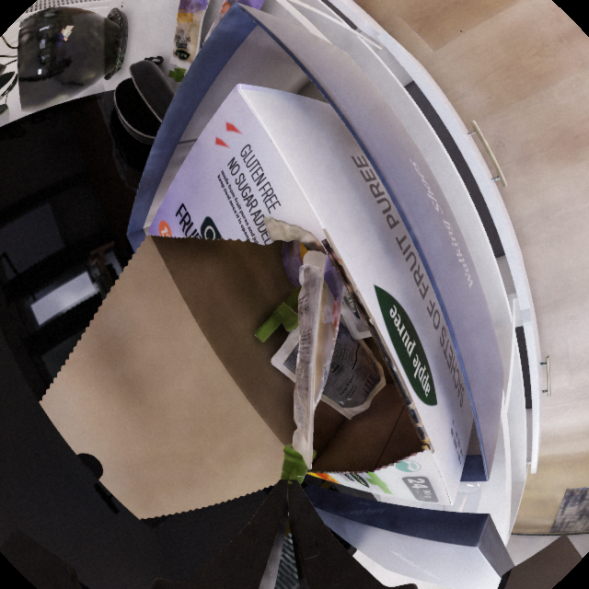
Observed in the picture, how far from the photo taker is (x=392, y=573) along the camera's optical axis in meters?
0.611

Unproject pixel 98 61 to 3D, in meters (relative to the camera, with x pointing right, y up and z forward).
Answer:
(-0.384, 0.458, 0.282)

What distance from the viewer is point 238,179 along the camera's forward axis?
3.84 inches

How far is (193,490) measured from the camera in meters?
0.159

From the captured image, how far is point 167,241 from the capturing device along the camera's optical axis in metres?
0.186

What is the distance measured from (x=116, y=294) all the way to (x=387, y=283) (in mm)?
173

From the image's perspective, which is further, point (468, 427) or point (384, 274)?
point (468, 427)

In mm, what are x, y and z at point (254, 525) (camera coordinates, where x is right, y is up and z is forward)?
(-14, -80, 69)

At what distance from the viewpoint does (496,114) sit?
16.97 inches

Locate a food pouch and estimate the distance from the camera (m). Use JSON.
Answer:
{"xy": [323, 307], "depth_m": 0.128}

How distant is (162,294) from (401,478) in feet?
0.644

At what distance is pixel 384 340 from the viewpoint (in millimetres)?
94

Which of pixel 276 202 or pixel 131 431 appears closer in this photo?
pixel 276 202

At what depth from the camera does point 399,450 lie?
7.18 inches

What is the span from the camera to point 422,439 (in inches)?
3.98

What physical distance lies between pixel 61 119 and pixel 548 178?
100.4cm

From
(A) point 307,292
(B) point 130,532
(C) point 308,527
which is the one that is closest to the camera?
(C) point 308,527

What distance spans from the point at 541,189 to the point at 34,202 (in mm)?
992
